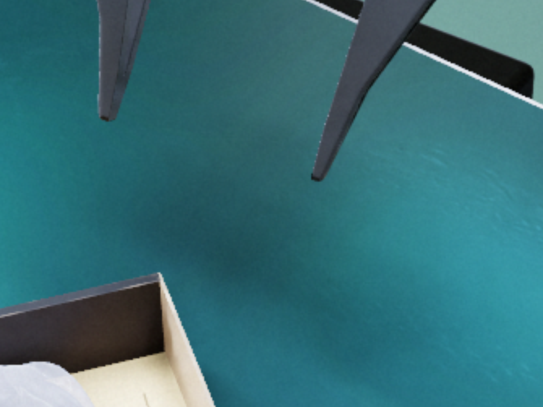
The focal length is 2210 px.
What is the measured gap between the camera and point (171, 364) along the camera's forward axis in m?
0.758

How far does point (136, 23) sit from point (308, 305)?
137mm

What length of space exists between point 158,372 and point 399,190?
0.129 m

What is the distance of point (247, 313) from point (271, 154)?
0.087 m

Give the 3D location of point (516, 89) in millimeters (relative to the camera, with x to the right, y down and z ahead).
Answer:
(154, -71, 1389)

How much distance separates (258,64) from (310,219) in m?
0.096

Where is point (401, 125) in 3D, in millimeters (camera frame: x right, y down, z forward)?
(50, -30, 858)

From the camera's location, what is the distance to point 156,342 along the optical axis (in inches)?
29.96

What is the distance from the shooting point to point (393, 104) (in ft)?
2.847

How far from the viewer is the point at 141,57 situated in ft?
2.930

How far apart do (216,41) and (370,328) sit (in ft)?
0.578

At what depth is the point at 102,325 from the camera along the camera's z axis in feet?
2.453

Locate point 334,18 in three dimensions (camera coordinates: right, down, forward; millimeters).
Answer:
(26, -76, 910)

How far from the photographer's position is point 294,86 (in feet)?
2.878

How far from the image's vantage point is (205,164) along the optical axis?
0.843 m

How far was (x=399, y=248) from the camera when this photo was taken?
805 millimetres

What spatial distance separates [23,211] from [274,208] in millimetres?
93

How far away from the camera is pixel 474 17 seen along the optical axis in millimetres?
2309
